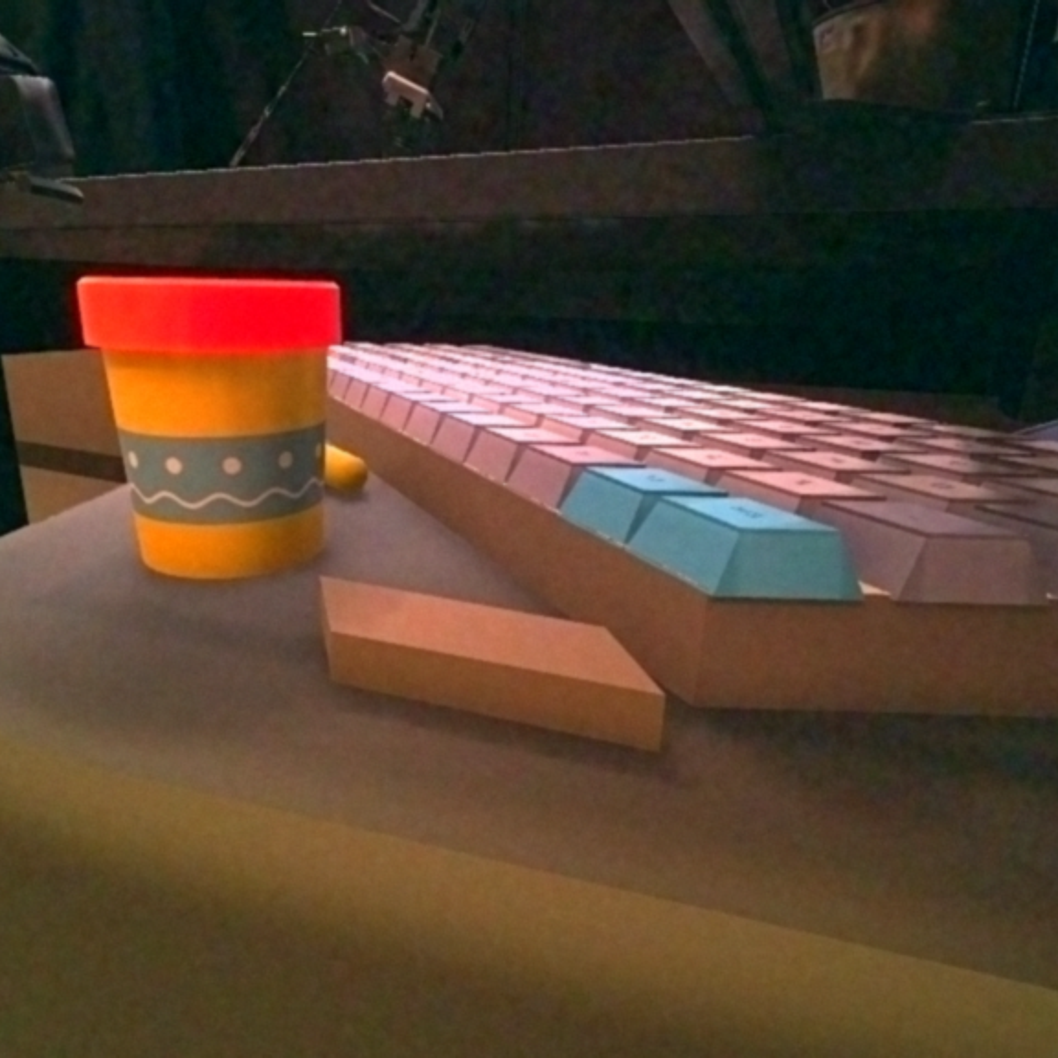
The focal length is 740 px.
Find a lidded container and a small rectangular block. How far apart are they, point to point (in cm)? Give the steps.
Lidded container: pixel (212, 471), depth ≈ 12.8 cm
Small rectangular block: pixel (585, 658), depth ≈ 9.3 cm
Difference in the image plane ≈ 6.5 cm
Depth difference = 12.8 - 9.3 = 3.5 cm
Distance = √(difference in the image plane² + depth difference²) = √(6.5² + 3.5²) = 7.4 cm
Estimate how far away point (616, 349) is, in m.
1.09
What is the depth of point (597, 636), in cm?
9.9
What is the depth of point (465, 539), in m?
0.16
